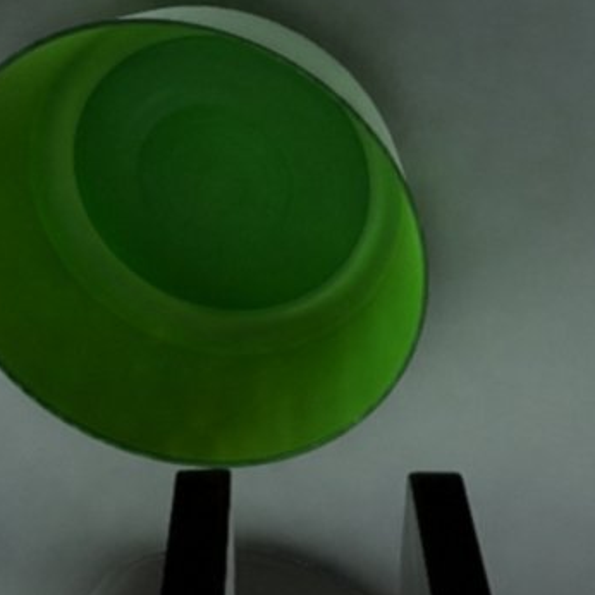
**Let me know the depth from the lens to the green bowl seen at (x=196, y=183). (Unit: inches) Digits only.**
11.1

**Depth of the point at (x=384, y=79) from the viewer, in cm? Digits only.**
25.8

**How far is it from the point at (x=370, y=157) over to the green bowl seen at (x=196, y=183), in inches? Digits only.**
1.9

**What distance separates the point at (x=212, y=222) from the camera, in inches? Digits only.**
11.3

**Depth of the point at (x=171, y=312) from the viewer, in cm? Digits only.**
30.6

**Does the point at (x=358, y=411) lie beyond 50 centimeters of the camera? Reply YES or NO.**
NO

